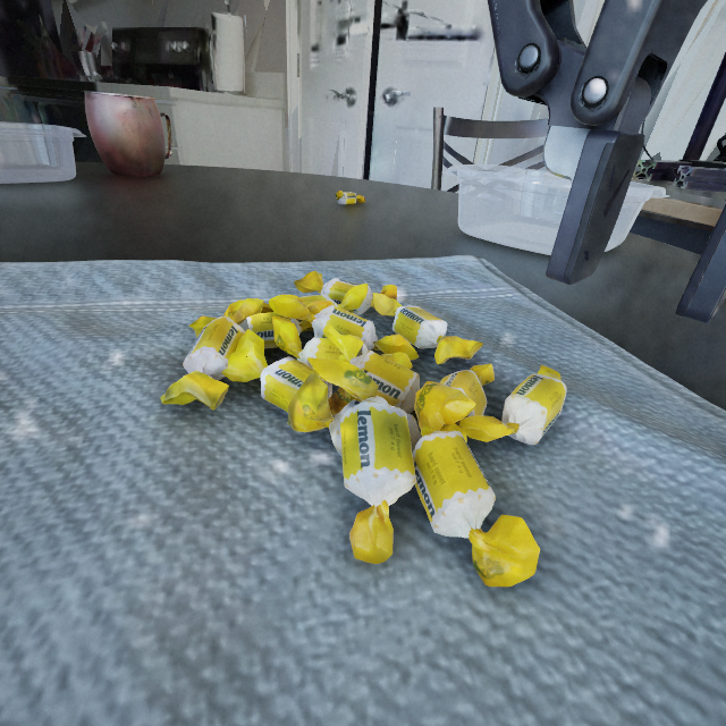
Measured point to point, the surface at (227, 597) and the chair at pixel (532, 126) are 1518 mm apart.
Along the camera's viewing axis, the empty clear plastic container at pixel (19, 158) is 461 mm out.
Out of the chair at pixel (532, 126) and the copper mug at pixel (132, 132), closest to the camera is the copper mug.
The distance of the sweet at pixel (383, 442) from the empty clear plastic container at pixel (19, 158) is about 589 mm.
The estimated depth of the yellow candy at pixel (543, 388) from the camera is 125 mm.
The depth of the sweet at pixel (383, 442) is 92 mm.
